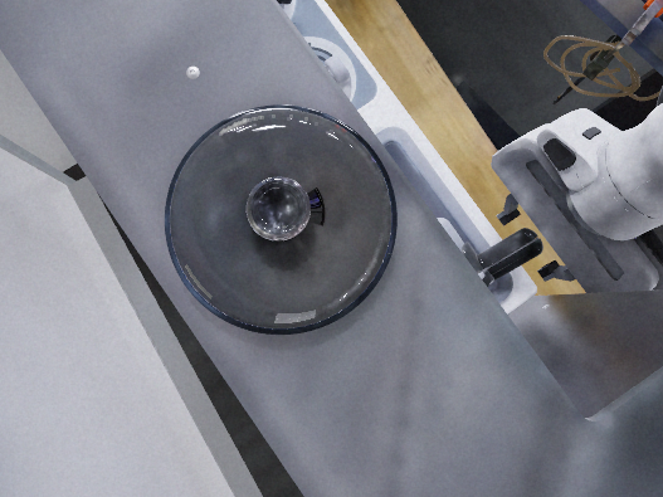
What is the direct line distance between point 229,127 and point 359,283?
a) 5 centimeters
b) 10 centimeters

b

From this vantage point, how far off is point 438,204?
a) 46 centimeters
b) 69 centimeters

b

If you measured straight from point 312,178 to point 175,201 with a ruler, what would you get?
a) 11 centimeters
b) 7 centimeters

b

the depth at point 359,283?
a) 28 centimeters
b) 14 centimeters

a

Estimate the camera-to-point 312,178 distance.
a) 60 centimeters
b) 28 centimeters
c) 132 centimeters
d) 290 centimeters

b

